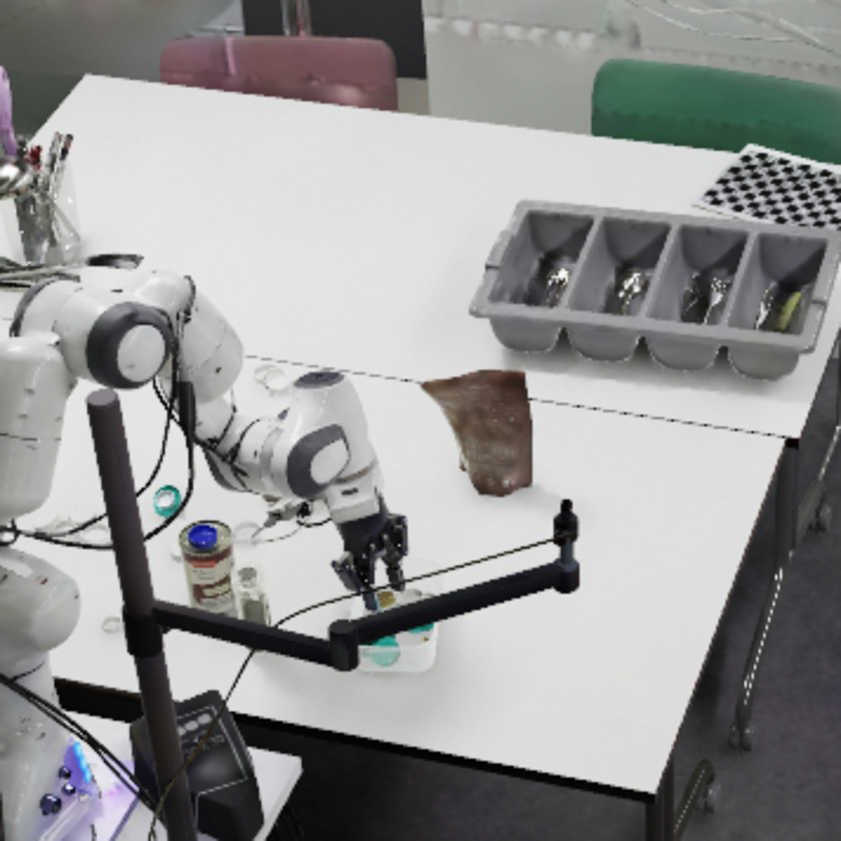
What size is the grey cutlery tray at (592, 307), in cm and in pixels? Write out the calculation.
Real size ≈ 52.7 cm
Edges: (485, 273), (826, 307)
Size in pixels = √((826 - 485)² + (307 - 273)²) = 343 px
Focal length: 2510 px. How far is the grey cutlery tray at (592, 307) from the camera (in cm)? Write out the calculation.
Depth = focal length × real size / size in pixels = 2510 × 52.7 / 343 = 385.6 cm
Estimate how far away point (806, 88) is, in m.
4.399
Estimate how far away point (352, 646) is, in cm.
261.9
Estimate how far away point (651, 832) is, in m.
3.728
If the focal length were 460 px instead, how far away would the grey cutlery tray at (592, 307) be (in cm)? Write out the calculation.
Depth = focal length × real size / size in pixels = 460 × 52.7 / 343 = 70.7 cm
